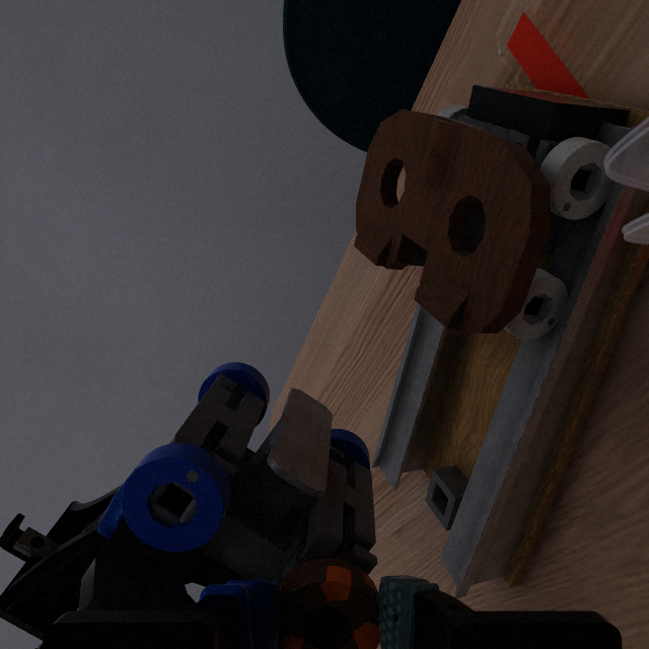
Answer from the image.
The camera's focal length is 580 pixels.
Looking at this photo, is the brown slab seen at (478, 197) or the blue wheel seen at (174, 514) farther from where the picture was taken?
The brown slab.

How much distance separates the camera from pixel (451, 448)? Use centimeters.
39.8 cm.

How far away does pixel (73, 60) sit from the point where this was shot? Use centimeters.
100.8 cm.

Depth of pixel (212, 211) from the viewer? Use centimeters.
117.2 cm.

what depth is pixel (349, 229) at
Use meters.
1.295 m.

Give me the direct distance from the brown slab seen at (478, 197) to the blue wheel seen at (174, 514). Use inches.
6.6 in.

